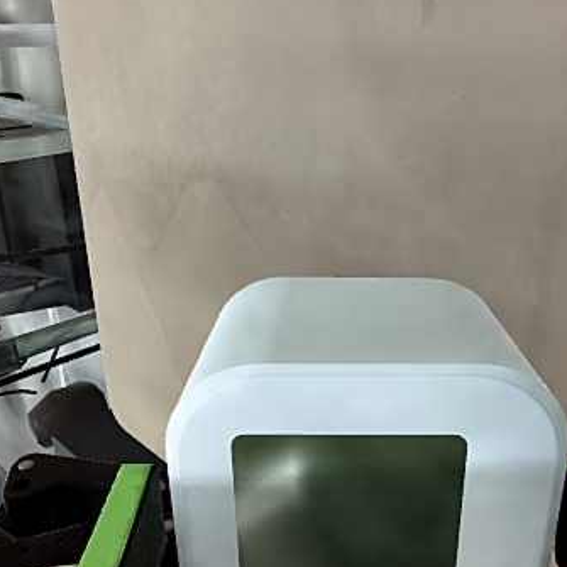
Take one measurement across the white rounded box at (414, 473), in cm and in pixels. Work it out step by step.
Physical size ~ 7.1 cm
Endpoints: (169, 473), (565, 473)
Apparent size = 565 - 169 = 396 px
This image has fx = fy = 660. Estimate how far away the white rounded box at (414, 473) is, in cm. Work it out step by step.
Depth = focal length * physical size / apparent size = 660 * 7.1 / 396 = 11.8 cm
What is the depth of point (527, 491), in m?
0.119
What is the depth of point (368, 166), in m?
0.357
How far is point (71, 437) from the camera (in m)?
1.783
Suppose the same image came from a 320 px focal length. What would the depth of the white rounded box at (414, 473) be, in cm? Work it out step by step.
Depth = focal length * physical size / apparent size = 320 * 7.1 / 396 = 5.7 cm
